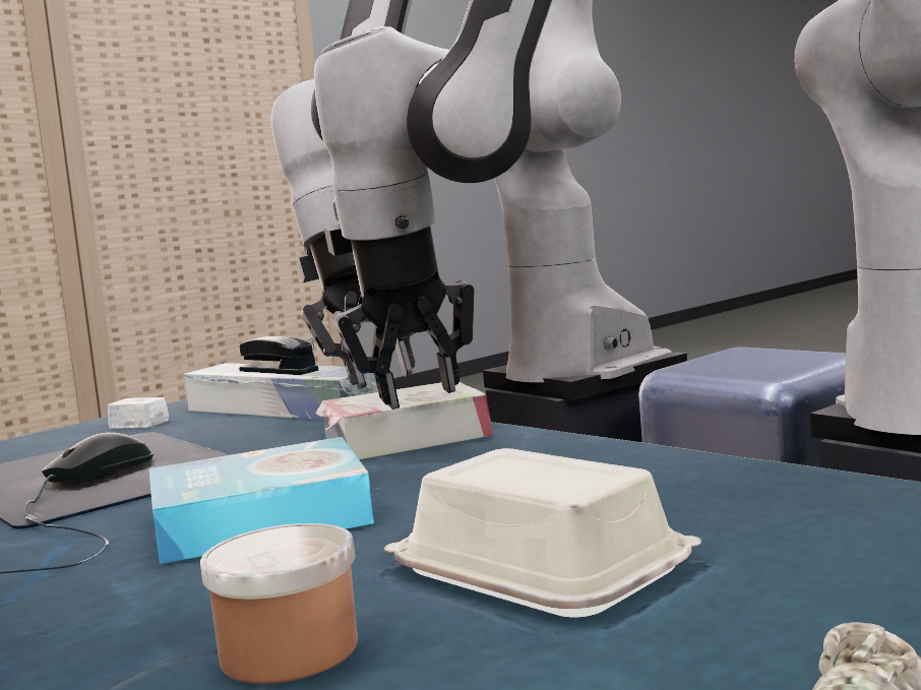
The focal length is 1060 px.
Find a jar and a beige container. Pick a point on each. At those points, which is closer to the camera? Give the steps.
Jar: pixel (273, 629), depth ≈ 56.5 cm
Beige container: pixel (517, 541), depth ≈ 65.0 cm
Compare the depths: 56.5 < 65.0
Closer to the camera: jar
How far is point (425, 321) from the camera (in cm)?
100.7
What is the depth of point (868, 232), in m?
0.924
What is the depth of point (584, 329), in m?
1.276
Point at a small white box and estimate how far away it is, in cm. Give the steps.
Position in the image: (127, 411)
Edge pixels: (107, 414), (167, 411)
Span in pixels = √((167 - 107)² + (414 - 411)²) = 60 px
Real span ≈ 7.1 cm
Distance = focal length × real span / span in pixels = 1060 × 7.1 / 60 = 125.4 cm
